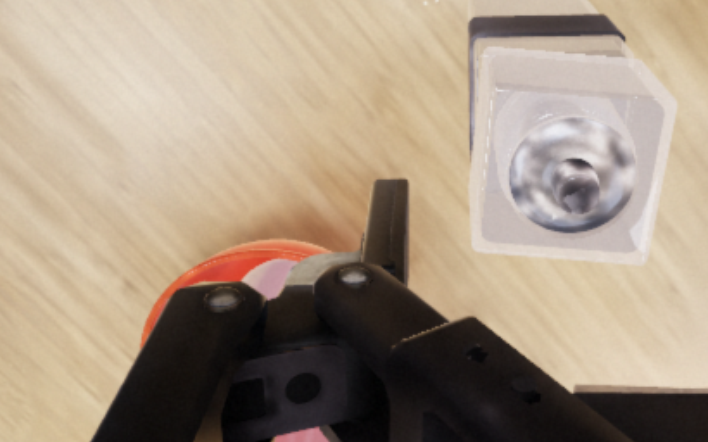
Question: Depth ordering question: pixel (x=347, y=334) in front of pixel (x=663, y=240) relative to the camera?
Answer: yes

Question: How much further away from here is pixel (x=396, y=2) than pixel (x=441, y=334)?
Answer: ~8.8 inches

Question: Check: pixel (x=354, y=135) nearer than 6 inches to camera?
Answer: no

